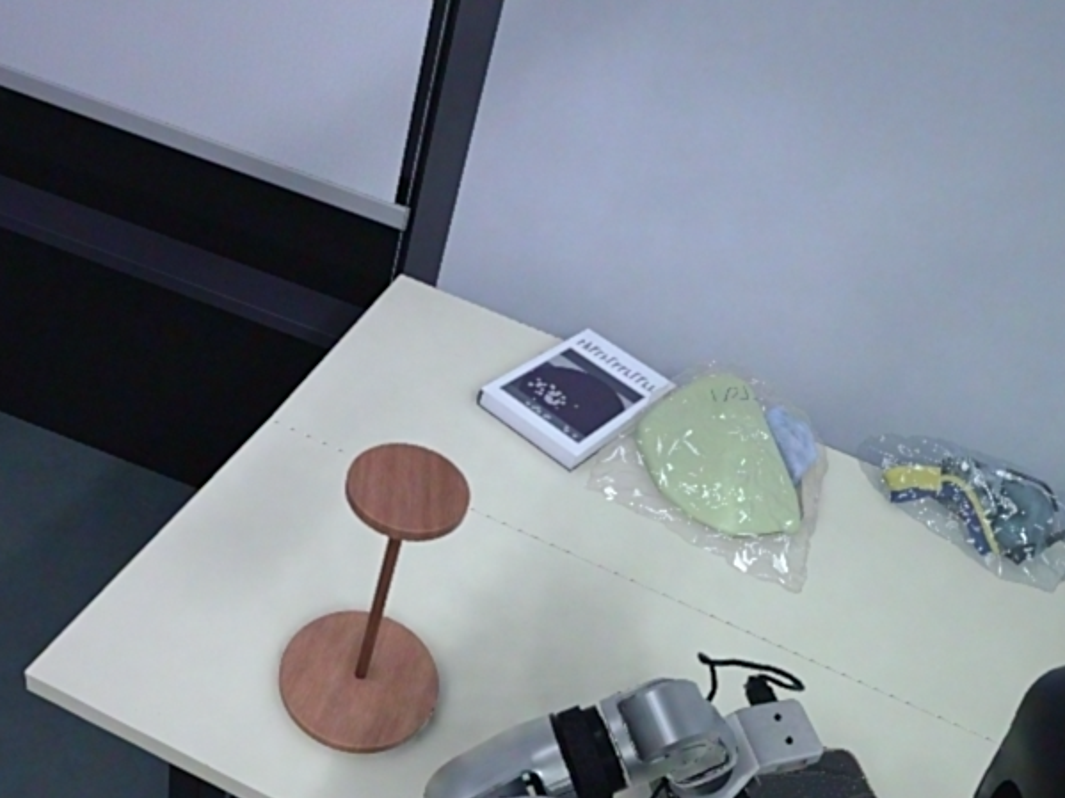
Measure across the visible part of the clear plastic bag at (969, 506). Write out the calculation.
Physical size ≈ 13.0 cm
Opposite edges: (947, 539), (1003, 458)
Size in the image = √((1003 - 947)² + (539 - 458)²) = 98 px
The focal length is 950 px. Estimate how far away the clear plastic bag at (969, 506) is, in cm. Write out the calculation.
Distance from the camera = focal length × physical size / size in the image = 950 × 13.0 / 98 = 126.0 cm
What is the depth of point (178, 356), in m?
1.833
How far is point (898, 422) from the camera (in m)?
1.349
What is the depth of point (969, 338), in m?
1.249
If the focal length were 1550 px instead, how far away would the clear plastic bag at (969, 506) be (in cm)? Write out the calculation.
Distance from the camera = focal length × physical size / size in the image = 1550 × 13.0 / 98 = 205.6 cm
